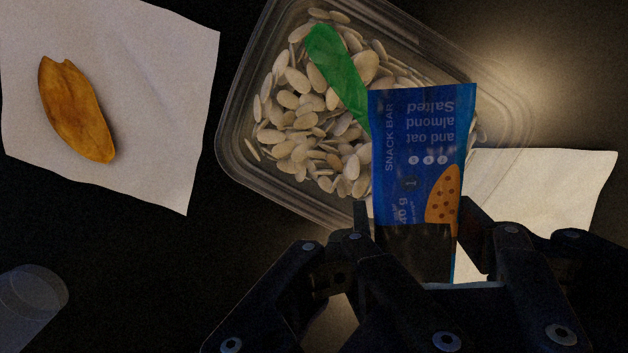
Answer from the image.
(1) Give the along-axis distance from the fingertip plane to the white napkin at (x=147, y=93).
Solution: 4.8 inches
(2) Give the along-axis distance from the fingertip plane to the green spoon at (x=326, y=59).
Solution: 2.8 inches
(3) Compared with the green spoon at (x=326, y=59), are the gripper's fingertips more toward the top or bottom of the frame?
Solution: Bottom
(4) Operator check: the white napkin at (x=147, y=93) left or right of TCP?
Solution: Left
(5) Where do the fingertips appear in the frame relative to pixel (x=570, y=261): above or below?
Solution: Above
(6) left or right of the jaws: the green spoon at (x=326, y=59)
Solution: Left
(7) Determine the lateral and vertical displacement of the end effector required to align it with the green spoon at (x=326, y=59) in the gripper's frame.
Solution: 1.9 inches left, 3.0 inches up
